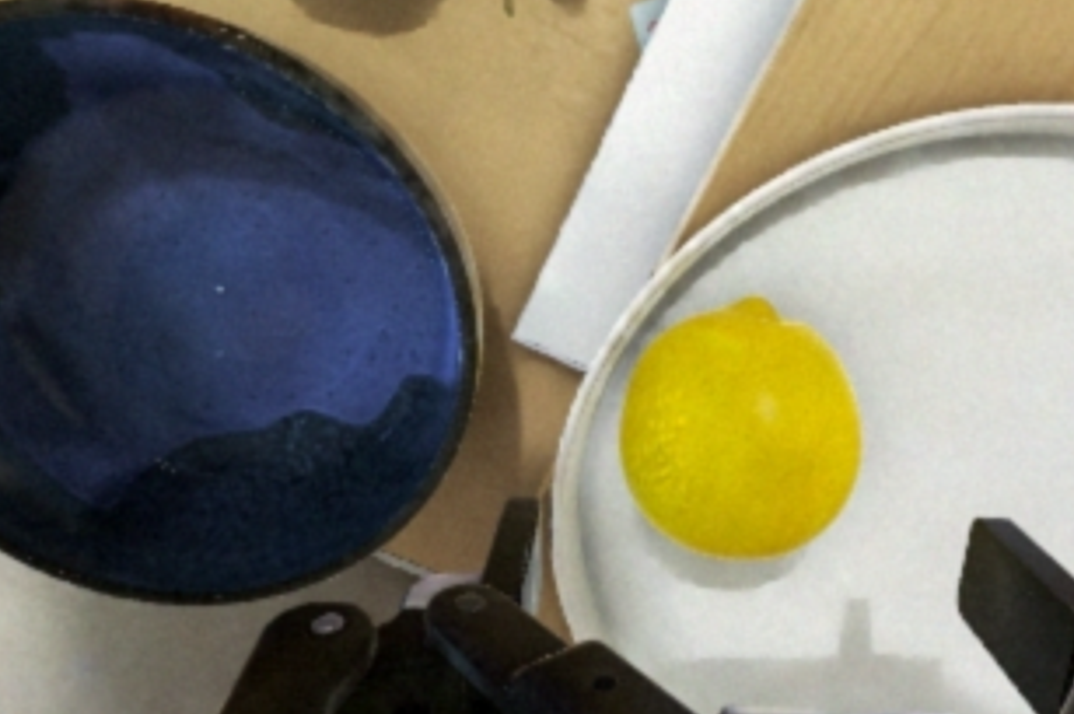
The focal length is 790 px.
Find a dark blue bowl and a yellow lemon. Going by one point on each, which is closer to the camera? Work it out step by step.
Dark blue bowl: at (239, 229), depth ≈ 26.8 cm
Yellow lemon: at (711, 400), depth ≈ 19.3 cm
Compare the depths: 19.3 < 26.8
Closer: yellow lemon
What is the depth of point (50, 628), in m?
0.38
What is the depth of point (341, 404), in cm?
28.8
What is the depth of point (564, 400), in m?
0.30
